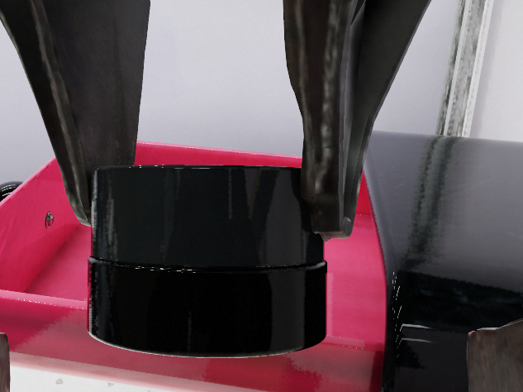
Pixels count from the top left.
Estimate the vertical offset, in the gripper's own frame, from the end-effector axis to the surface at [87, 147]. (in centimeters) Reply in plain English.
The TCP, moving up or down in the gripper's own frame to center on the surface at [87, 147], needs to go 1.3 centimeters up.
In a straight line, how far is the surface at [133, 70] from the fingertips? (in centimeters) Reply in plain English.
The Euclidean distance from the gripper fingertips to the surface at [133, 70] is 7.9 centimeters.
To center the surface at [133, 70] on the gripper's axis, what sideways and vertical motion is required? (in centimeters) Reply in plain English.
The alignment correction needed for the surface at [133, 70] in the end effector's frame is 1.7 centimeters left and 2.5 centimeters up.
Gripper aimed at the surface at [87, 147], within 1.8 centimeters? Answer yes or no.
No
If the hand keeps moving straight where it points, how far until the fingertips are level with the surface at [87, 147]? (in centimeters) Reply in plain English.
The approach depth from the fingertips to the surface at [87, 147] is about 4.9 centimeters.
